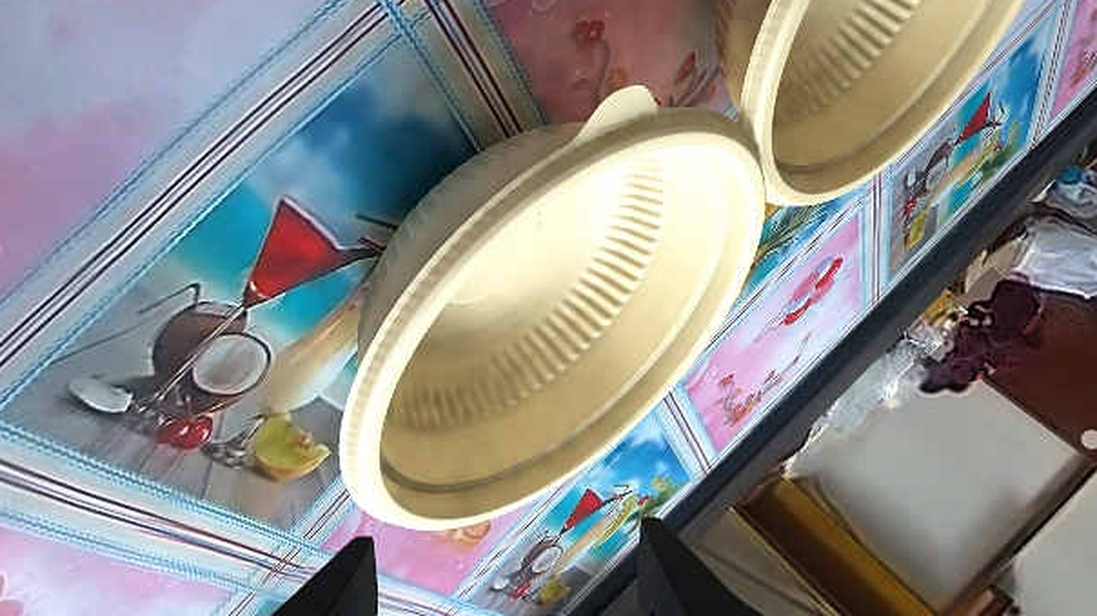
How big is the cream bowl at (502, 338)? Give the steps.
Real size ≈ 13.8 cm
Edge pixels: (348, 493), (725, 116)
Apparent size = √((725 - 348)² + (493 - 116)²) = 533 px
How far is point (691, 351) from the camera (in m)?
0.33
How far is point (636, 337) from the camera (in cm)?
33.9
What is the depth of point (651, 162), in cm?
29.9
